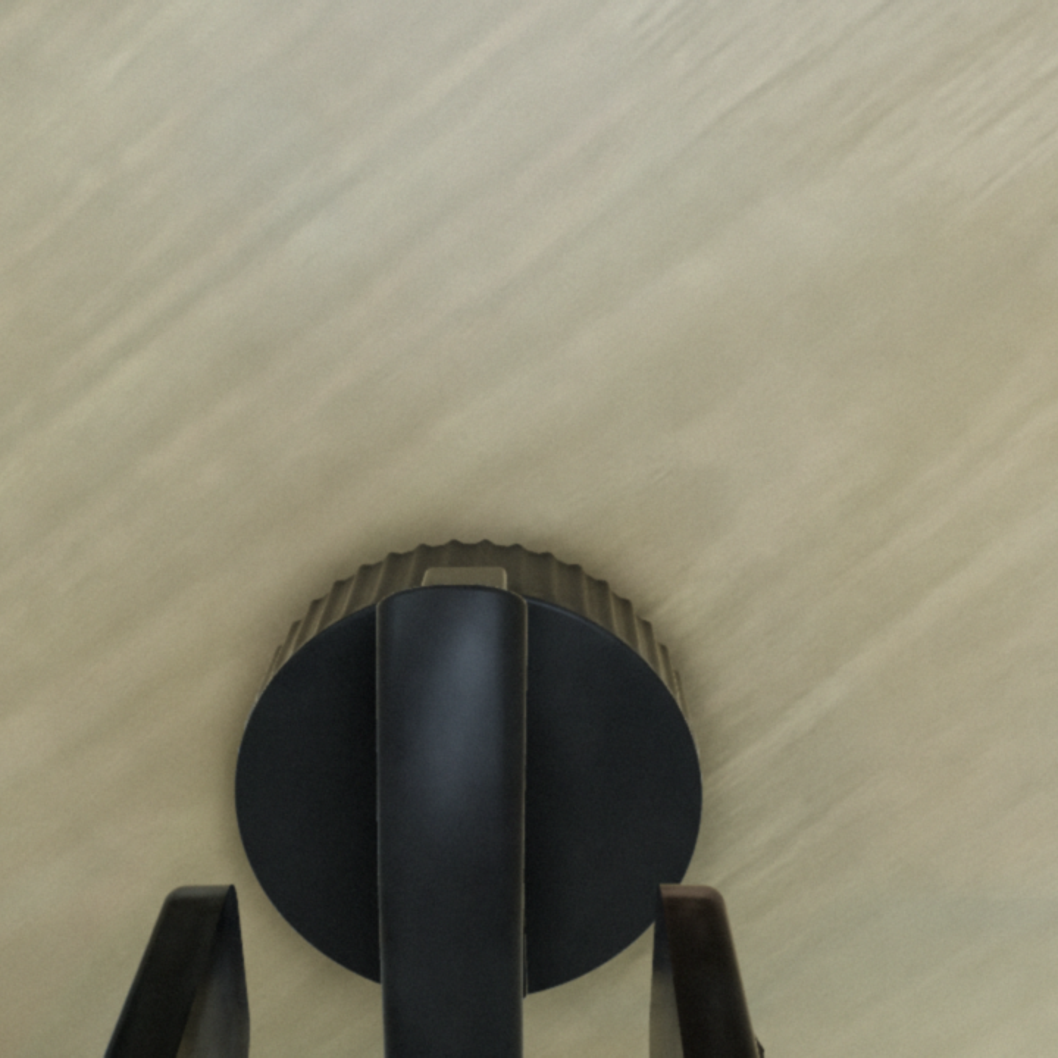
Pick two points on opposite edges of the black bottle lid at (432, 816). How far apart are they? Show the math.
Real size ≈ 7.0 cm
Edges: (288, 922), (666, 646)
Size in pixels = sqrt((666 - 288)^2 + (922 - 646)^2) = 468 px
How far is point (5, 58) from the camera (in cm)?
17.0
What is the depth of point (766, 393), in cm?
18.3
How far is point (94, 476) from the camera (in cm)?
18.7
